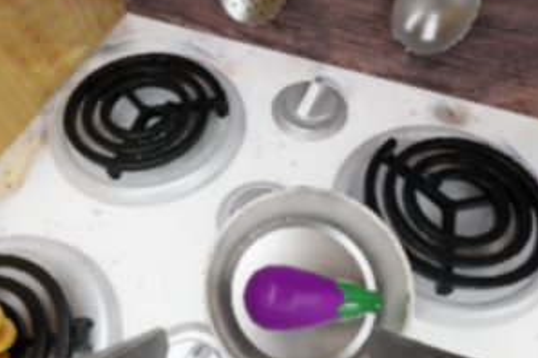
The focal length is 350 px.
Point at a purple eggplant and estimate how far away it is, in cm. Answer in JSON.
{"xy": [308, 297], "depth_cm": 15.7}
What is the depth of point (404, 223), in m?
0.19
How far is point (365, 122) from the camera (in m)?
0.25
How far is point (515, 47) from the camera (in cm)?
21.7
